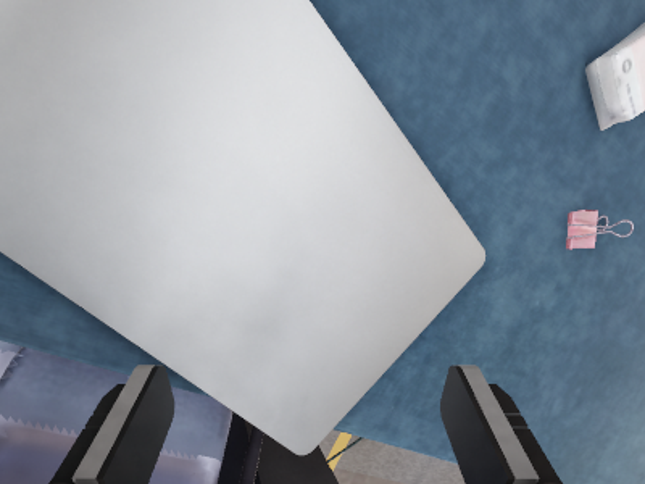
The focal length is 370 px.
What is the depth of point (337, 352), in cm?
26.8
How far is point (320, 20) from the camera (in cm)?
21.3
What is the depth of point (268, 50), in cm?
20.7
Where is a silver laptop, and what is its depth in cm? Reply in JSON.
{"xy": [113, 147], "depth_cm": 19.5}
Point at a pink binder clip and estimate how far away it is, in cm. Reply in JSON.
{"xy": [581, 231], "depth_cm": 32.2}
